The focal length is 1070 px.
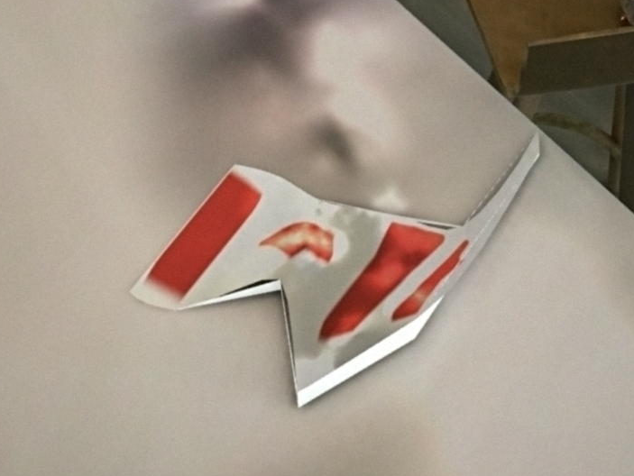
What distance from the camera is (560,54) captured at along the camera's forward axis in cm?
130.4

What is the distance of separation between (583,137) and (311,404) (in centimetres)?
148.4

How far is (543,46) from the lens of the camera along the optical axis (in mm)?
1288

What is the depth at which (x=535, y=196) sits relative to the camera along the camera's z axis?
0.905 m

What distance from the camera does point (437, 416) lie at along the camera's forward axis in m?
0.790

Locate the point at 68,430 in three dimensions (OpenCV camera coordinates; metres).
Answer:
(-0.183, 0.141, 0.786)

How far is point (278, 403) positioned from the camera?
79.7 centimetres

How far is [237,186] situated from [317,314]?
0.509 feet

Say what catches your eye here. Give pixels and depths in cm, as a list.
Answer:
- red-white angular panel [328,250]: 86.4 cm
- wooden chair [561,20]: 149.4 cm

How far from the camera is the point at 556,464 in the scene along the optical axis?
76.8cm

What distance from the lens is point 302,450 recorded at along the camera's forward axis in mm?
775

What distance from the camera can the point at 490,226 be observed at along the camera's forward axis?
2.846 ft

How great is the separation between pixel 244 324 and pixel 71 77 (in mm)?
319

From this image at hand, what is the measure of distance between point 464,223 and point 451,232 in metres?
0.018

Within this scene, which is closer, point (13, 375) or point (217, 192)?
point (13, 375)

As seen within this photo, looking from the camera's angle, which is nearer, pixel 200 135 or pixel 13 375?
pixel 13 375

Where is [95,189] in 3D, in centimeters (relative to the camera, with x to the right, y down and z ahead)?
(-19.1, -4.1, 91.5)
